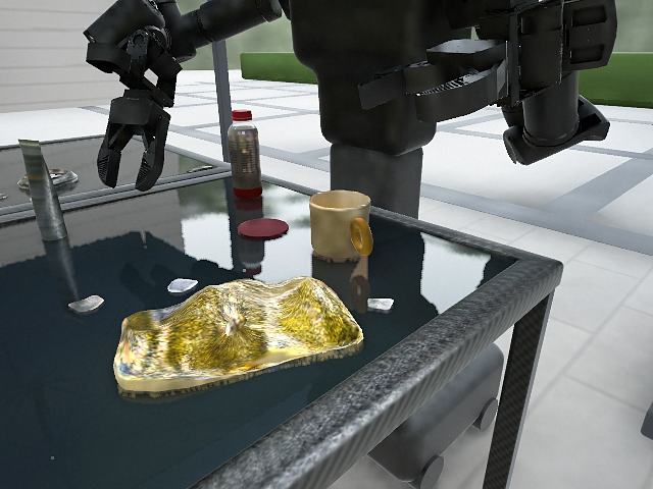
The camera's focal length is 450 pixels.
Between the tall striped container at (49,223) and the clear bottle at (242,152), the object deeper in the scene is the clear bottle.
Of the cream mug at (342,237) and the yellow snack wrapper at (200,325), the one in front from the camera's view is the yellow snack wrapper.
Measured point to point, the clear bottle at (242,152) and the cream mug at (342,237) are 352 millimeters apart.
